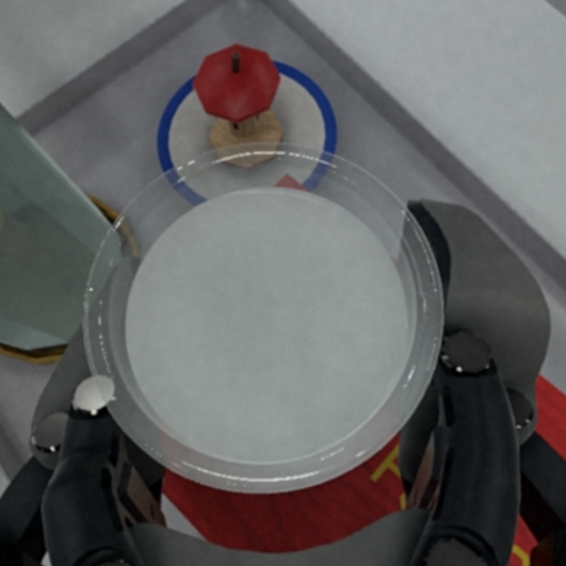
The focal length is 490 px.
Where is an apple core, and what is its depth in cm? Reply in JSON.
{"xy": [229, 89], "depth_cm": 21.7}
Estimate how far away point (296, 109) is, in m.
0.274
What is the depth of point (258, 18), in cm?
30.1
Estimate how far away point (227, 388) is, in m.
0.083
